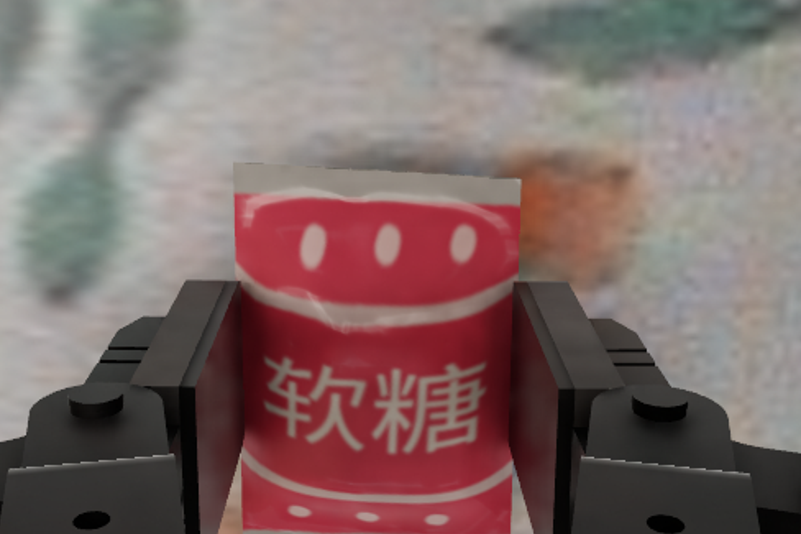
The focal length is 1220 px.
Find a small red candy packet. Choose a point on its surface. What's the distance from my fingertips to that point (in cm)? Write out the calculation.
Where the fingertips would meet: pixel (376, 371), depth ≈ 15.0 cm
Small red candy packet: pixel (401, 475), depth ≈ 15.0 cm
Ahead = object depth − fingertip depth = 15.0 − 15.0 = 0.0 cm
Right of the fingertips ≈ 0.3 cm
Down from the fingertips ≈ 1.3 cm
Straight-line distance = √(ahead² + right² + down²) = √(0.0² + 0.3² + 1.3²) = 1.3 cm
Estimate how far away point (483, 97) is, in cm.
17.8
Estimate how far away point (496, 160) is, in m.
0.180
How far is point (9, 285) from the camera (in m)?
0.186
